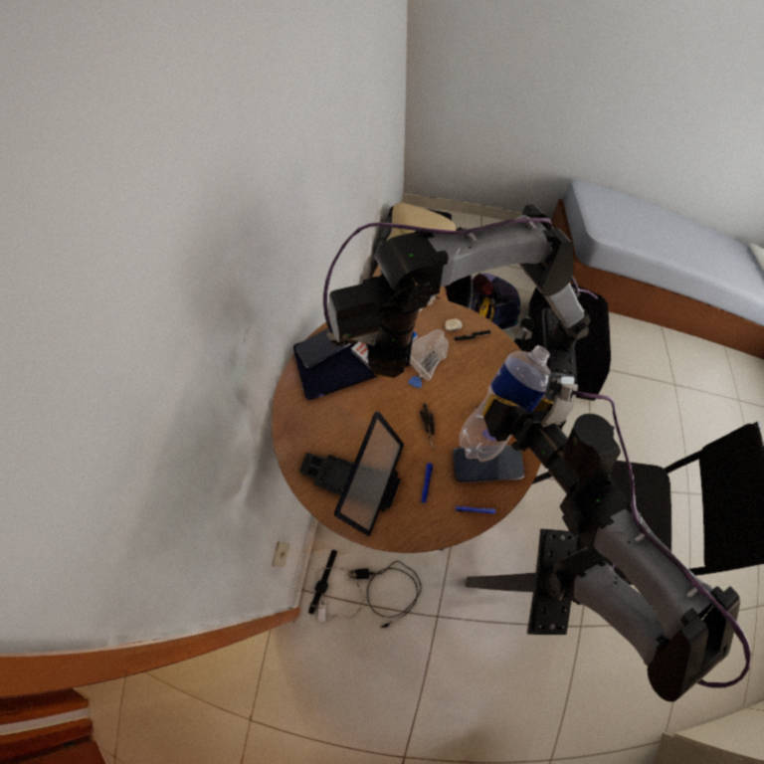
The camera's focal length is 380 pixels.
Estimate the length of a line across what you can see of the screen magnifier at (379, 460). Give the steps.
Real size ≈ 16.0 cm
Edge pixels: (338, 494), (403, 442)
Apparent size = √((403 − 338)² + (494 − 442)²) = 83 px
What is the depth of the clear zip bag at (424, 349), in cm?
85.8
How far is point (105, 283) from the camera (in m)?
0.30
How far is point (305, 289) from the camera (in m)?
0.91
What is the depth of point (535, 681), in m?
1.06
